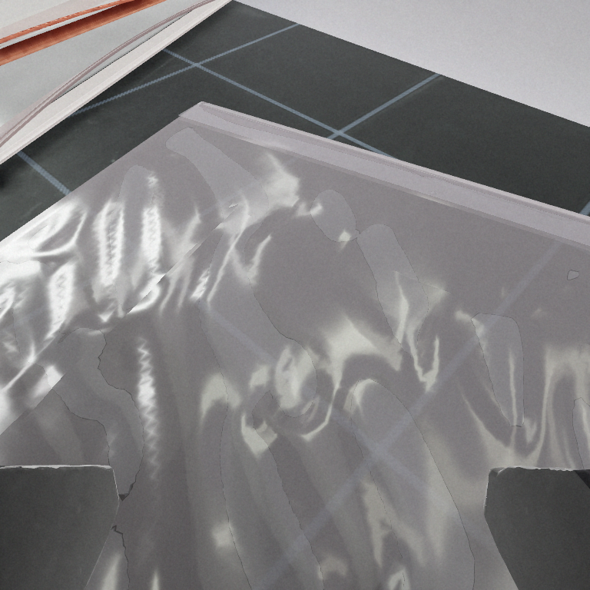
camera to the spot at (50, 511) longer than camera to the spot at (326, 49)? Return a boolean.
false
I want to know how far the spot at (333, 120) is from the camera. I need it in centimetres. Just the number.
22.5
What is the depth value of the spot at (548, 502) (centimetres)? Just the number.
7.8
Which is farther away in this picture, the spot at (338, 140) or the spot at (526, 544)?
spot at (338, 140)
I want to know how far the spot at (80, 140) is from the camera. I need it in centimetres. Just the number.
21.3
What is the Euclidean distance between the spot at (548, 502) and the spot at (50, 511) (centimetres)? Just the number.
8.1
